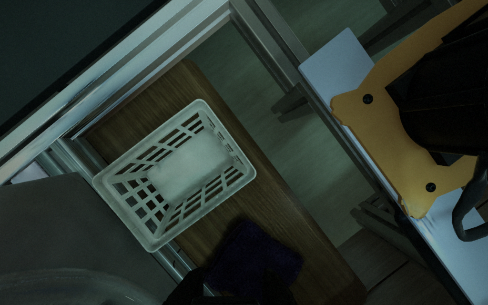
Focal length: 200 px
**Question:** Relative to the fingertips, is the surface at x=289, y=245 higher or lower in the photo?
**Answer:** The surface at x=289, y=245 is higher in the photo.

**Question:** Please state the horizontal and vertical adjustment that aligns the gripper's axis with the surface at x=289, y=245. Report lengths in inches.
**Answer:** The in-plane displacement from the gripper axis to the surface at x=289, y=245 amounts to 2.9 inches right and 1.8 inches down.

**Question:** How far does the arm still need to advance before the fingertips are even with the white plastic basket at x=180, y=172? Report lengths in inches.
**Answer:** Along the tool axis, the white plastic basket sits beyond the tool tip by 5.0 inches.

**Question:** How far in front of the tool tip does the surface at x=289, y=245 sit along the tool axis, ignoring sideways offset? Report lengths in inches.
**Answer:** To be level with the surface at x=289, y=245, the gripper must still advance 5.5 inches.

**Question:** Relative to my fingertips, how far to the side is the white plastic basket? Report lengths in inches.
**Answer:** To line the gripper up with the white plastic basket, it needs to move 3.1 inches left.

